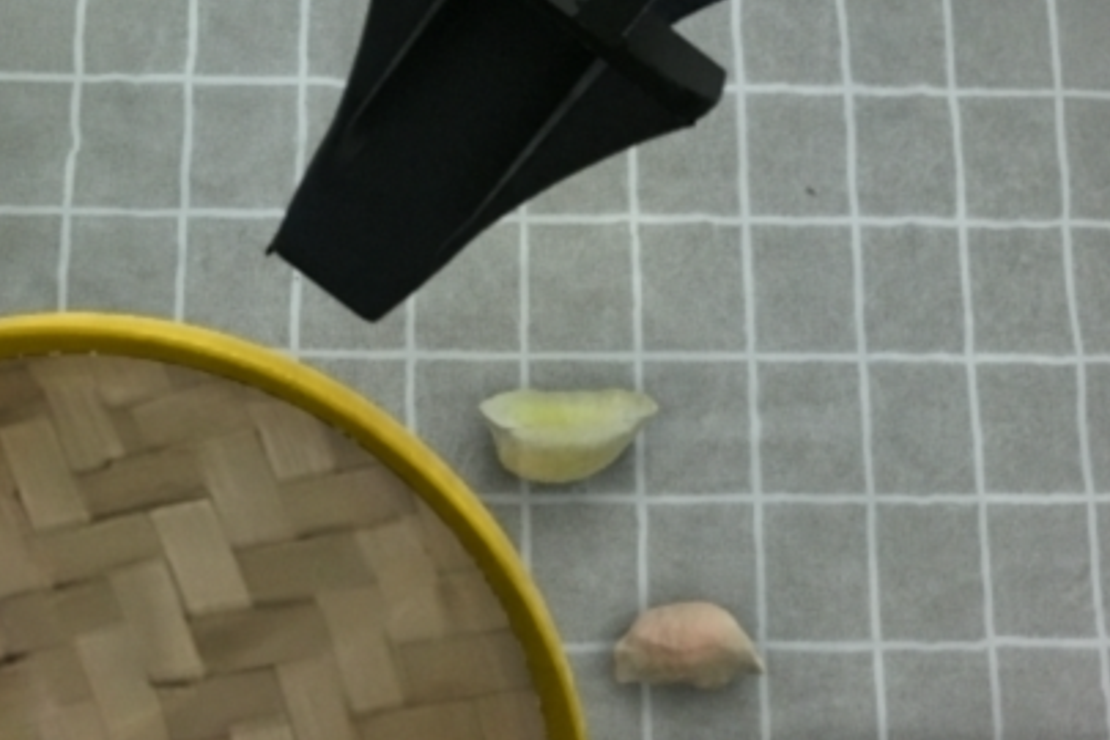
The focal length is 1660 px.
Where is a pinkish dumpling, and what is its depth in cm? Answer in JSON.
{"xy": [692, 653], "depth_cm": 52.4}
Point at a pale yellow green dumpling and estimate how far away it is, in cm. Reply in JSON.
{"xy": [527, 420], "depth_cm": 53.1}
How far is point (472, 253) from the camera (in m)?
0.564
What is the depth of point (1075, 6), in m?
0.603
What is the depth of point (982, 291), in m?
0.578
